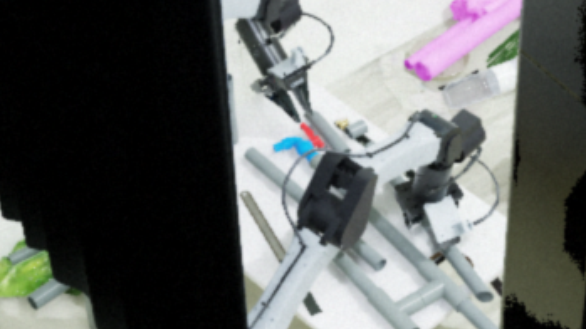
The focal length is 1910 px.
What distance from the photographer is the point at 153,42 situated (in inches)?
82.58

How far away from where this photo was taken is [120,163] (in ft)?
7.98

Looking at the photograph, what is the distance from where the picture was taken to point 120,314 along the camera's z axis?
275.7 centimetres

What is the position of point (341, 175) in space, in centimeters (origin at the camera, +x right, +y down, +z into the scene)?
(7.4, 1.7, 291.3)

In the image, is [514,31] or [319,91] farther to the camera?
[514,31]

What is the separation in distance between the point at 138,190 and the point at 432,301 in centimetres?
87.9

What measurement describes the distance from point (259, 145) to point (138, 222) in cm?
99.9

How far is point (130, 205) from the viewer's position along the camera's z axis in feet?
8.16

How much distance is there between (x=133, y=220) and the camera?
2.51 metres

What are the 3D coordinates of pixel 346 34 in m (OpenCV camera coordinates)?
(0.108, -0.261, 3.839)

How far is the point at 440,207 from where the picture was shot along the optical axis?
10.358 feet

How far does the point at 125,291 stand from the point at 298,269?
1.200 ft

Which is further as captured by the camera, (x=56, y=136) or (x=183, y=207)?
(x=56, y=136)

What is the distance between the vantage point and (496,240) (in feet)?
10.62

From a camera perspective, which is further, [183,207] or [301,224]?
[301,224]

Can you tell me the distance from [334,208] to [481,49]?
1.12m

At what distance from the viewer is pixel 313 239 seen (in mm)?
2900
